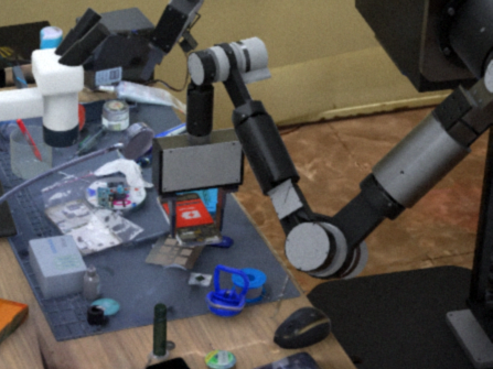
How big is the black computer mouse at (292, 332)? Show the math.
Real span ~ 9.4 cm
Edges: (274, 342), (327, 316)
Span in the image = sqrt((327 - 274)**2 + (342 - 316)**2) = 59 px
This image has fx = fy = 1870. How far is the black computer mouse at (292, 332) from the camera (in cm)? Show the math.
Distance = focal length * real span / span in the image = 1870 * 9.4 / 59 = 297.9 cm
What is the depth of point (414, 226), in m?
4.552
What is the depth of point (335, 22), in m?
4.830
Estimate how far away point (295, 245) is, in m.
2.818
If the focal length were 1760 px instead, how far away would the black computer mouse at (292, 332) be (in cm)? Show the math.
Distance = focal length * real span / span in the image = 1760 * 9.4 / 59 = 280.4 cm
